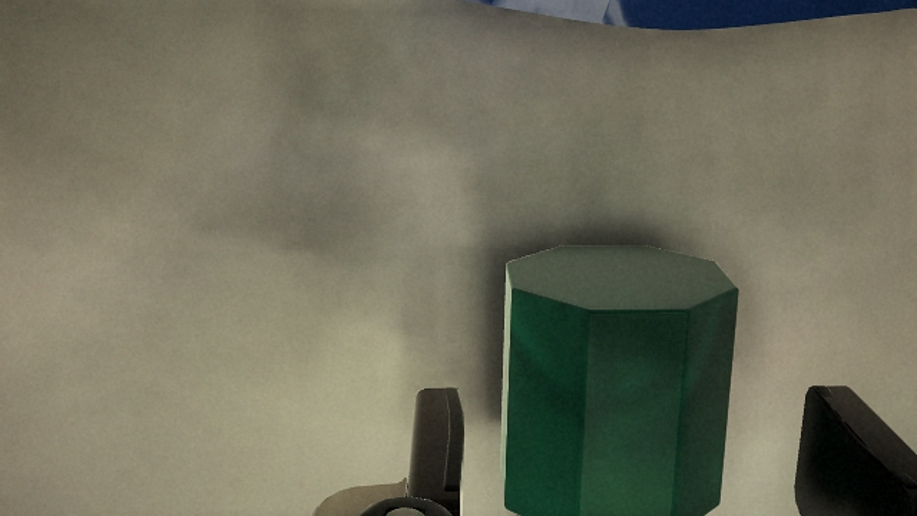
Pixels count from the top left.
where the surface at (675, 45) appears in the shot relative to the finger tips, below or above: Above
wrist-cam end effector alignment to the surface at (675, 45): Right 12 millimetres, up 58 millimetres
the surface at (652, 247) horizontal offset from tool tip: Right 9 millimetres
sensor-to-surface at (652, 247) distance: 191 millimetres
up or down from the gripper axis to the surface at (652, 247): Up
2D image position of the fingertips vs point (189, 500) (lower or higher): Higher
